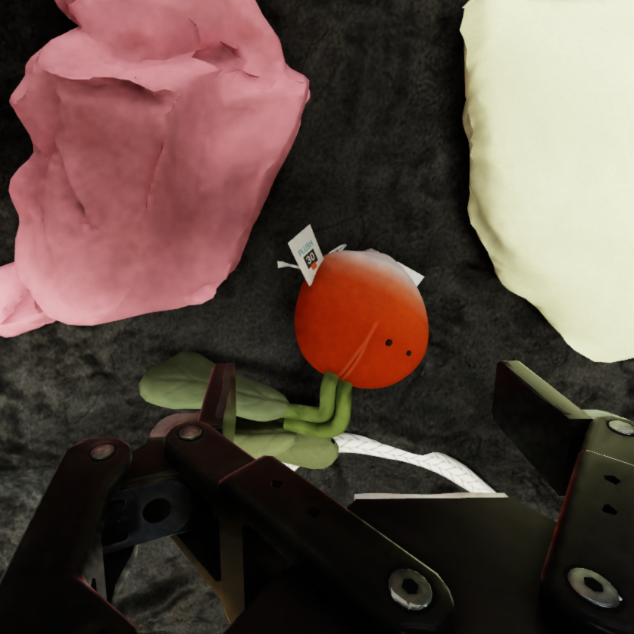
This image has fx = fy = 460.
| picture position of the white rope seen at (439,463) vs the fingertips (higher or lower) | lower |
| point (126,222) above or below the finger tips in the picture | above |
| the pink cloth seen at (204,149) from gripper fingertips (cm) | 12.7 |
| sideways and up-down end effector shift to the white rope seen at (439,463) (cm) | right 8.2, then down 12.5 |
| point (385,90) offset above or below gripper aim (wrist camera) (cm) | up 11.3 |
